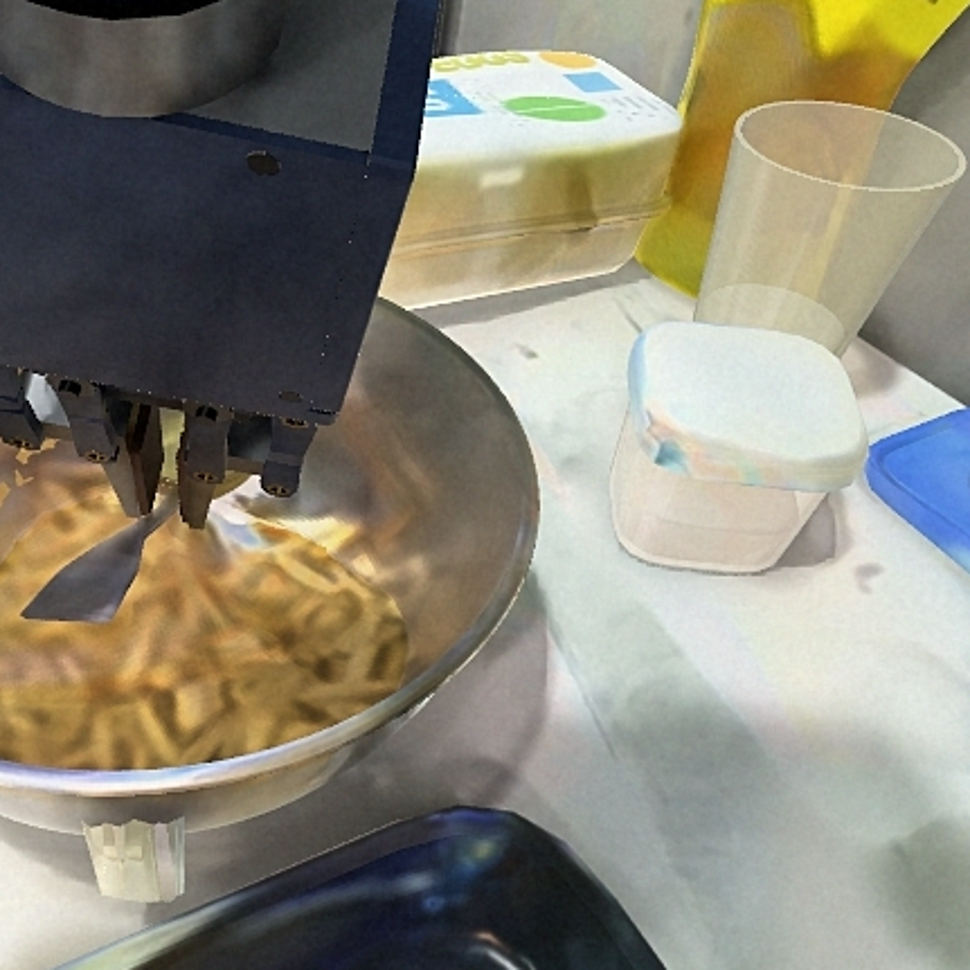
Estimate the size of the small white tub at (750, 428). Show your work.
Actual span ≈ 9.7 cm
Edge pixels: (723, 573), (758, 329)
Span in pixels = √((758 − 723)² + (573 − 329)²) = 246 px
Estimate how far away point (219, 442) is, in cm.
22.3
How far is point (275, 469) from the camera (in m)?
0.24
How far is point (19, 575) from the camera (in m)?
0.35
